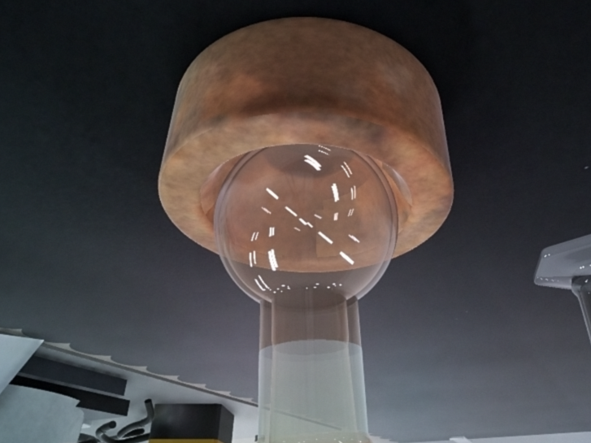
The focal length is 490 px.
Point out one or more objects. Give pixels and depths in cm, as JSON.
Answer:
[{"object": "brown ring-shaped stand", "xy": [317, 98], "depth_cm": 10.2}]

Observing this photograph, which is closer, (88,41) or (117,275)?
(88,41)

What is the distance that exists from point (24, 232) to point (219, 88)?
14.7 cm

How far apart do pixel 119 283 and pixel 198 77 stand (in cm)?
16.9

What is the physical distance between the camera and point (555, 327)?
300 millimetres

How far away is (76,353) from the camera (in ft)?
1.224

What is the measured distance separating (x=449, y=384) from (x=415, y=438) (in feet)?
1.178

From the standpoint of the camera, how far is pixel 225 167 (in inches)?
5.36

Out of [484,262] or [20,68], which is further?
[484,262]

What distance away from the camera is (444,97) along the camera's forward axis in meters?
0.138

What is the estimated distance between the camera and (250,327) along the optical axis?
31.4 centimetres

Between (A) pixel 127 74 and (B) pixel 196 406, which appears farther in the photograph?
(B) pixel 196 406

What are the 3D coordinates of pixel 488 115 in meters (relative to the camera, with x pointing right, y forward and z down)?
(0.057, 0.143, -0.031)

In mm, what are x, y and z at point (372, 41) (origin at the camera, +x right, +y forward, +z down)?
(18, 115, -42)

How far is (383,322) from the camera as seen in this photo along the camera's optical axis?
300 millimetres

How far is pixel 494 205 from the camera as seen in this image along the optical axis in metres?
0.184

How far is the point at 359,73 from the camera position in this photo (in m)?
0.108

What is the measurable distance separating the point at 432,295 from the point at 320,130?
0.595ft
